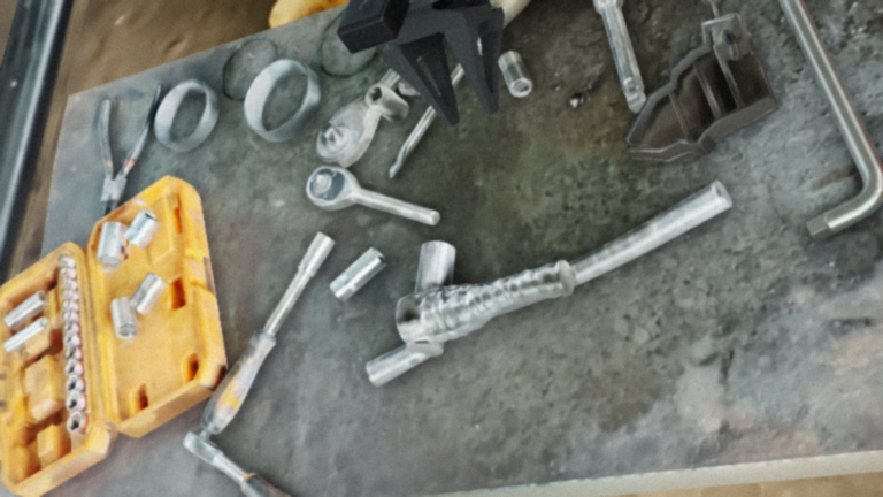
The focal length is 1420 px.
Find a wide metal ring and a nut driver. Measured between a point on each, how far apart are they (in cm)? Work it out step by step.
Wide metal ring: pixel (288, 130), depth: about 134.3 cm
Nut driver: pixel (228, 392), depth: about 124.0 cm
Offset in the image plane: about 24.1 cm
Depth offset = 134.3 - 124.0 = 10.3 cm
Straight-line distance = sqrt(offset in the image plane^2 + depth offset^2) = sqrt(24.1^2 + 10.3^2) = 26.2 cm
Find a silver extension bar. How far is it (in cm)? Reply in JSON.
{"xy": [626, 59], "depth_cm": 113.9}
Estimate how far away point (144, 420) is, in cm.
128.5
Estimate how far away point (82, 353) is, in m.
1.36
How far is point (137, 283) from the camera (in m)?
1.38
